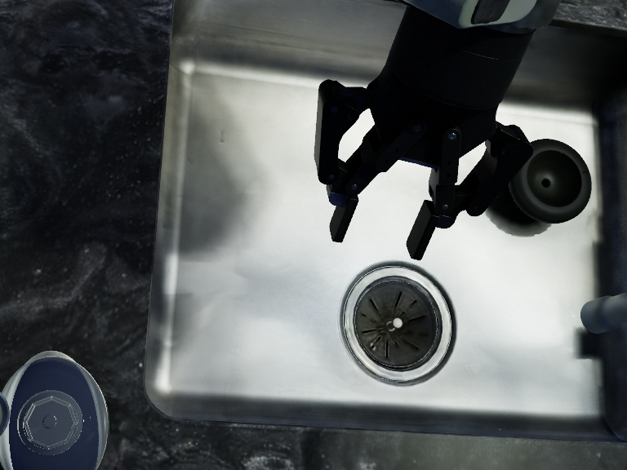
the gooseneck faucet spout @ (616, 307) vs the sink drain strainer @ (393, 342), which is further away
The sink drain strainer
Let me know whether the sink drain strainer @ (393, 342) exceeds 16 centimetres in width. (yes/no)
No
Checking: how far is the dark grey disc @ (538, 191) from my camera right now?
Roughly 92.9 centimetres
